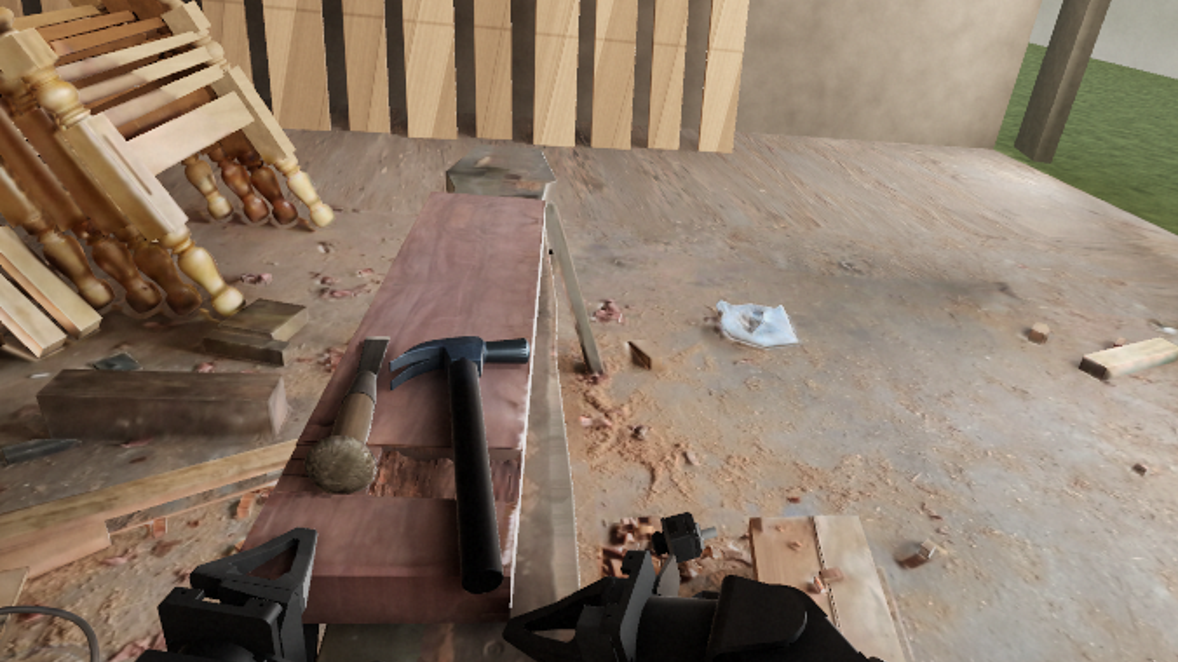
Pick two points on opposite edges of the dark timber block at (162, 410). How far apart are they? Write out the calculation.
True size ≈ 12.2 cm
Edge pixels: (162, 371), (162, 440)
Size in pixels = 440 - 371 = 69 px
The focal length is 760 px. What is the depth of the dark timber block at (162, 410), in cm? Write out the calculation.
Depth = focal length * true size / size in pixels = 760 * 12.2 / 69 = 134.4 cm
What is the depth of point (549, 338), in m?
0.90
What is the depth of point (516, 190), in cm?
136.1
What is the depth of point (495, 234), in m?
1.04
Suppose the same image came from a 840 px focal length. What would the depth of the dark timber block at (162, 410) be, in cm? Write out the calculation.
Depth = focal length * true size / size in pixels = 840 * 12.2 / 69 = 148.5 cm
